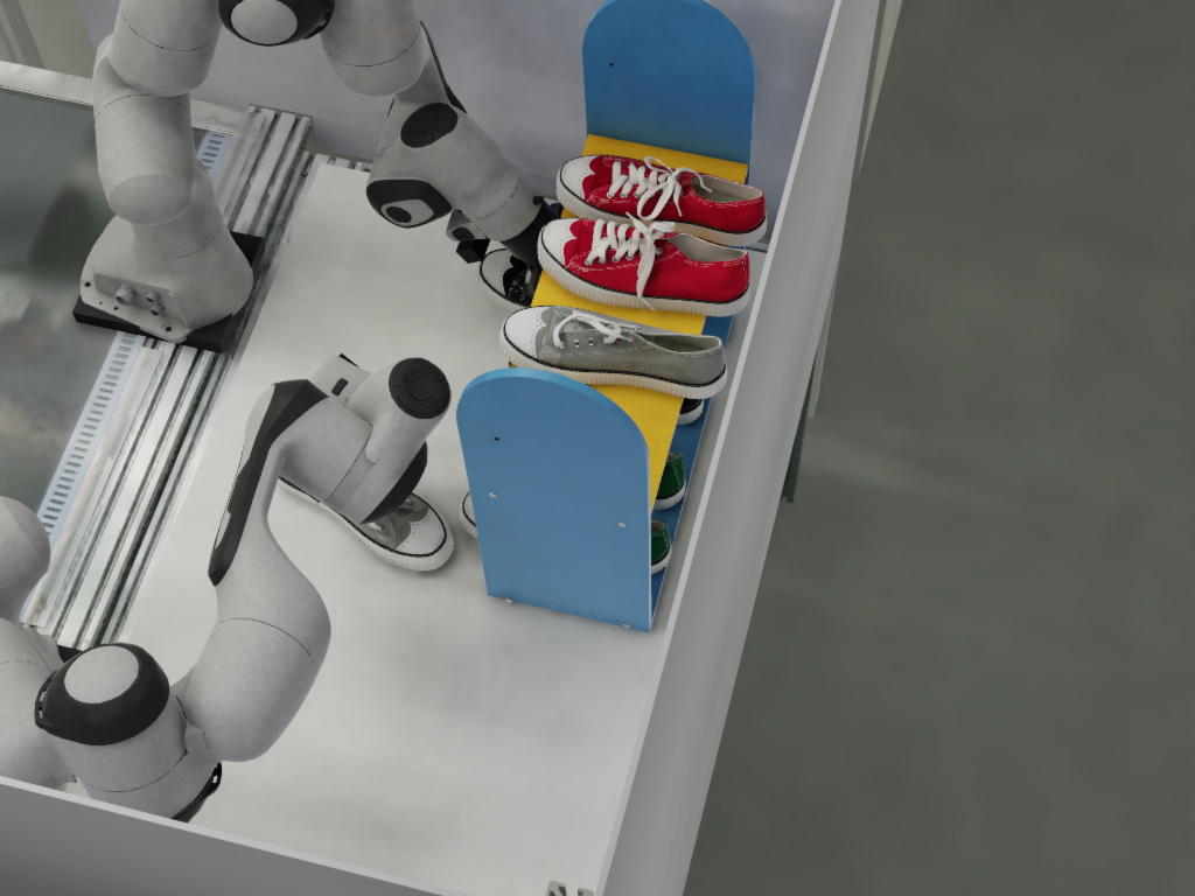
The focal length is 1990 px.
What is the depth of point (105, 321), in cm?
257.6
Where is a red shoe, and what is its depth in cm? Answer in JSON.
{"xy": [586, 268], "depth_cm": 225.2}
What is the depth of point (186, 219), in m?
2.392
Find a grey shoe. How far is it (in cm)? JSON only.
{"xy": [540, 338], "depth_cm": 219.8}
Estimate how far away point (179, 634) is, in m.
2.388
